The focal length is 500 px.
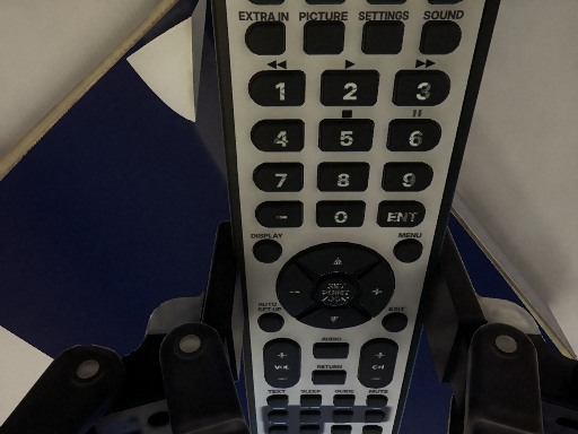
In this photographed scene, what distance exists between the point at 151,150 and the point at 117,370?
93mm

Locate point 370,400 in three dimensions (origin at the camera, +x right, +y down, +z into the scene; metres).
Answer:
(0.025, 0.056, 0.154)

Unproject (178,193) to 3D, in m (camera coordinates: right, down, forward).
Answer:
(-0.039, -0.008, 0.179)

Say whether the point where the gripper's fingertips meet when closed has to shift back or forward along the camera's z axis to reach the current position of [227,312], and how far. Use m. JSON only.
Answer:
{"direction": "back", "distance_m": 0.036}

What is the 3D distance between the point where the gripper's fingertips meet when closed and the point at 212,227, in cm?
6.0

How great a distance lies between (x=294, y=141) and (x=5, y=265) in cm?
15.6

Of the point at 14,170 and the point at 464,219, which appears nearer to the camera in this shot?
the point at 14,170

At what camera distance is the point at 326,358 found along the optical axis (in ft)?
0.465

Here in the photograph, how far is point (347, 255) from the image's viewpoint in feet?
0.389

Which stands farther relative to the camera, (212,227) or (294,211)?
(212,227)

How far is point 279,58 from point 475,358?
0.221 feet

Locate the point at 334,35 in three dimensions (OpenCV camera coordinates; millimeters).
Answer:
(8, -32, 88)

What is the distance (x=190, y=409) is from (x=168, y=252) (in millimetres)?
115

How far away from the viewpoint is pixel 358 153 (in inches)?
4.08

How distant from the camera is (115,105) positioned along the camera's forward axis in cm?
16.0

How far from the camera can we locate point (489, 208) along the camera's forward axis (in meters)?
0.239

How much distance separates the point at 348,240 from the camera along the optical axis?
11.8 centimetres

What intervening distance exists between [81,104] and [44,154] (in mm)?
25

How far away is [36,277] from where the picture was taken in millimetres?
204

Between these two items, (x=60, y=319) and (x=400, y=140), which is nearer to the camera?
(x=400, y=140)

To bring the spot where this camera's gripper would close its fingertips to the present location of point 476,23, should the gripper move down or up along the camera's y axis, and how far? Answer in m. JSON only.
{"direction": "up", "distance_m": 0.041}

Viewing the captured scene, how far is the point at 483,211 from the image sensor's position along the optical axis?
0.788ft

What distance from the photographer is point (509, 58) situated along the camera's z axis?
7.73 inches

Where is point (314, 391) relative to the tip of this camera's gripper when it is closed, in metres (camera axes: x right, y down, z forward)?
(-0.004, 0.047, 0.010)

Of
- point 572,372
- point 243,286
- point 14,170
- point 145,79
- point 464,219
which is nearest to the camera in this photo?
point 572,372

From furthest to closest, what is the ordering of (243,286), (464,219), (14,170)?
(464,219) > (14,170) > (243,286)

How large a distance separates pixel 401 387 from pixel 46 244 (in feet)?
0.462
